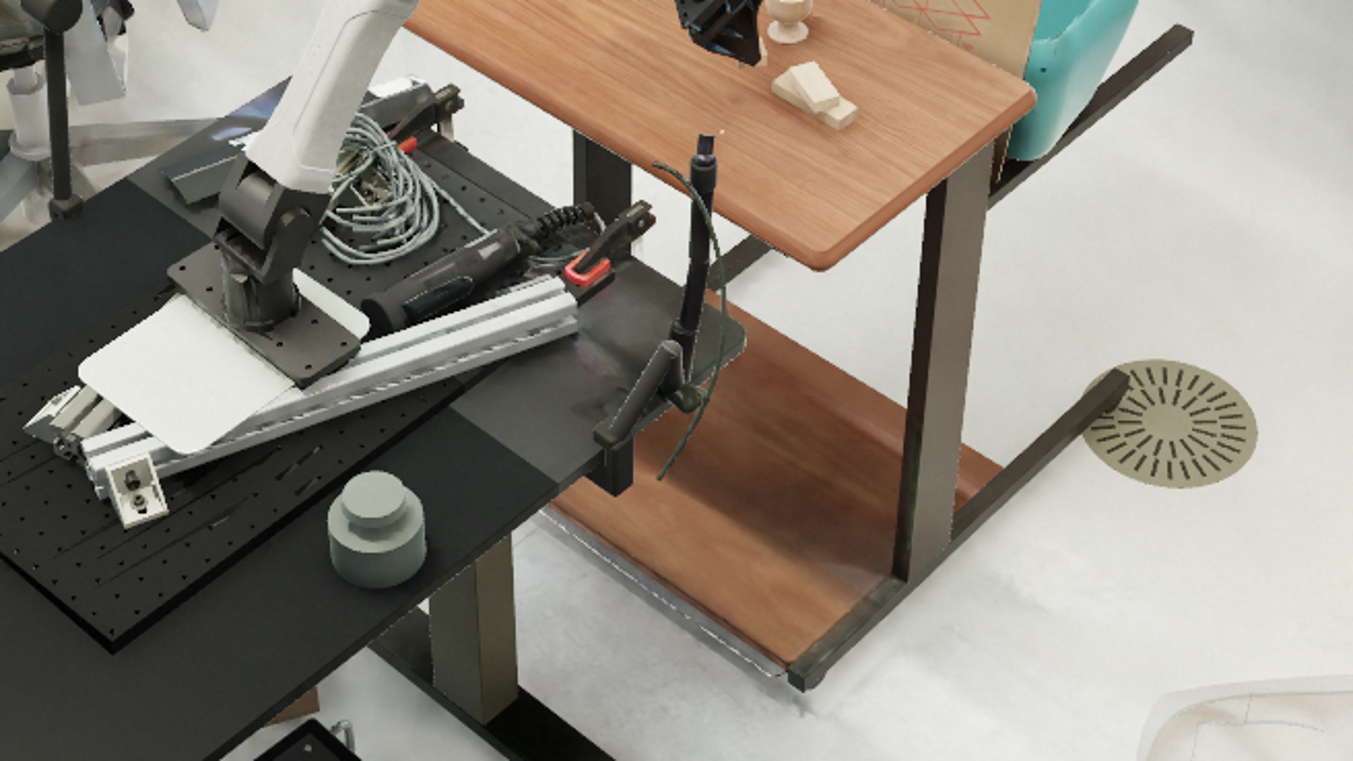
The width of the grey-green cylinder at (x=361, y=526) is 0.08 m.
In camera coordinates, the grey-green cylinder at (x=361, y=526) has a depth of 2.24 m.
